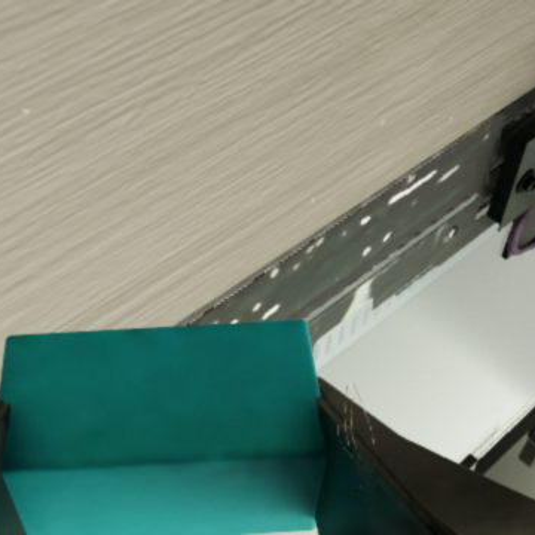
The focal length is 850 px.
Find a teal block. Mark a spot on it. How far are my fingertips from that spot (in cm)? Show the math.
Where the fingertips would meet: pixel (157, 374), depth ≈ 14.3 cm
Teal block: pixel (207, 388), depth ≈ 13.2 cm
Forward = object depth − fingertip depth = 13.2 − 14.3 = -1.1 cm
Right of the fingertips ≈ 0.8 cm
Down from the fingertips ≈ 0.1 cm
Total distance = √(forward² + right² + down²) = √((-1.1)² + 0.8² + 0.1²) = 1.4 cm
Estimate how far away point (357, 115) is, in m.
0.377
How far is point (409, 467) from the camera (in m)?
0.096
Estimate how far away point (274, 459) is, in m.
0.125
